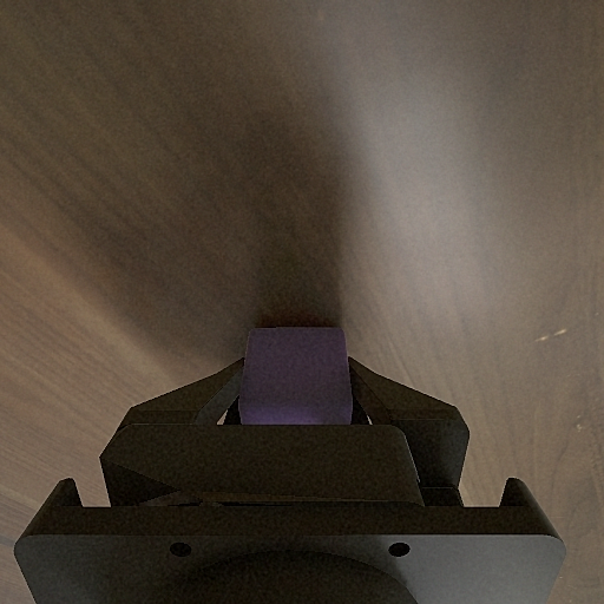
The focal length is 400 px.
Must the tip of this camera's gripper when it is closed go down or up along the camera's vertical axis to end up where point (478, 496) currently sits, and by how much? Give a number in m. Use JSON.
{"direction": "down", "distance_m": 0.106}

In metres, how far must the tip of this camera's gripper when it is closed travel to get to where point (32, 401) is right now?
0.15

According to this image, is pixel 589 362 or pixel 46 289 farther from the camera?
pixel 589 362

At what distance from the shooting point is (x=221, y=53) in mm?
109

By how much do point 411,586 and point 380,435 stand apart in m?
0.03

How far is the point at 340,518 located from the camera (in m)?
0.07

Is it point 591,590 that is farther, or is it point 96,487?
point 591,590

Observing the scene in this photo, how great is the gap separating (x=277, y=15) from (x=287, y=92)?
18 millimetres

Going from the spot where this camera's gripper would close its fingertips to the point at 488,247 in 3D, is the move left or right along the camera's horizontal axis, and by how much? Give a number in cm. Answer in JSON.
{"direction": "right", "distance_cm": 7.2}

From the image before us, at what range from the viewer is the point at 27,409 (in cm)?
21.6

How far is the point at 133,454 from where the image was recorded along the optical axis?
89 mm

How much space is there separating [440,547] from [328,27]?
0.405 ft

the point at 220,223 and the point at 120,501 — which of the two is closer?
the point at 120,501

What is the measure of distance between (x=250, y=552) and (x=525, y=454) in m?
0.23

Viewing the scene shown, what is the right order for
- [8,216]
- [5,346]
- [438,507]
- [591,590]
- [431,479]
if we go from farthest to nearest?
[591,590] > [5,346] > [8,216] > [431,479] > [438,507]

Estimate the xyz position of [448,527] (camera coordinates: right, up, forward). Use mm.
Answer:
(27, -41, 73)

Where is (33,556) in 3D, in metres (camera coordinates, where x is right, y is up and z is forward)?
(-0.050, -0.047, 0.074)

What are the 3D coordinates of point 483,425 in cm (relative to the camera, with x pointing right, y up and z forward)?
(10.2, -6.9, 22.3)

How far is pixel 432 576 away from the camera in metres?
0.08

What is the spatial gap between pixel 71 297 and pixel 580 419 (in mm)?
264

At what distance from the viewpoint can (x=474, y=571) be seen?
0.07 meters

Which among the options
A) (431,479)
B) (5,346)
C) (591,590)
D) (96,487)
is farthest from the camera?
(591,590)

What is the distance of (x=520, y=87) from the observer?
11.4 cm

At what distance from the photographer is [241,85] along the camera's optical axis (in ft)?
0.38

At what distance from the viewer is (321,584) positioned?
6.8 centimetres

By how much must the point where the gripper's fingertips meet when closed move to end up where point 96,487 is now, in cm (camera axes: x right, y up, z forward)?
(-13.9, -9.8, 9.6)

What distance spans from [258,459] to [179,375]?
0.390 ft
